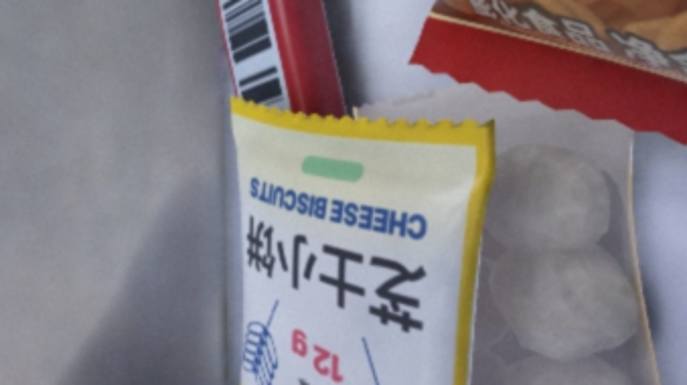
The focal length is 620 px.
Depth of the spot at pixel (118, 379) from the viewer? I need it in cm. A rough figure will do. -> 16 cm
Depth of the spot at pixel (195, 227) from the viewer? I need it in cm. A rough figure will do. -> 18 cm
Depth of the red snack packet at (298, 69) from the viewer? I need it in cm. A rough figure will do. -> 13 cm
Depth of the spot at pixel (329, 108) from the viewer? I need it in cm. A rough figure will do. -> 13 cm
